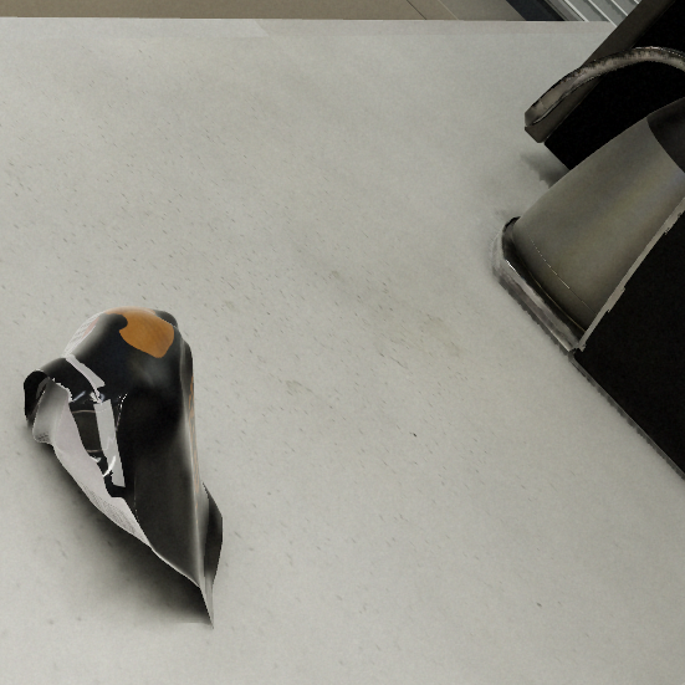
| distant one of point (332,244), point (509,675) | point (332,244) |
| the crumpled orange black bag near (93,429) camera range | 863 mm |
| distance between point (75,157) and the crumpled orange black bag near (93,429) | 365 mm |
